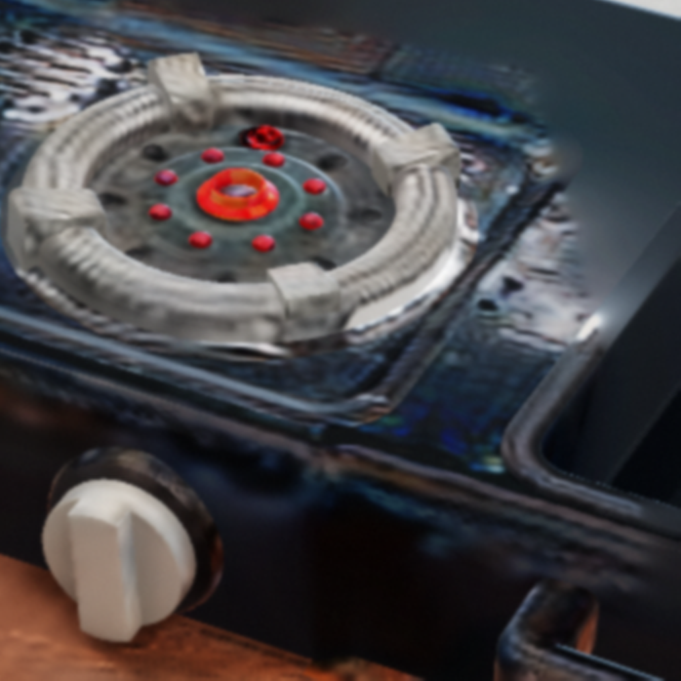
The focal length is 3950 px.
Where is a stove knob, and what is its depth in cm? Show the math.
Pixel: (107, 540)
Opposite edges: (82, 482), (155, 623)
Apparent size = √((155 - 82)² + (623 - 482)²) = 159 px
Actual size ≈ 2.9 cm
Distance from the camera = focal length · actual size / apparent size = 3950 · 2.9 / 159 = 72.0 cm
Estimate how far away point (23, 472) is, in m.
0.73
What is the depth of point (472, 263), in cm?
74.8
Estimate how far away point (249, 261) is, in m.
0.74
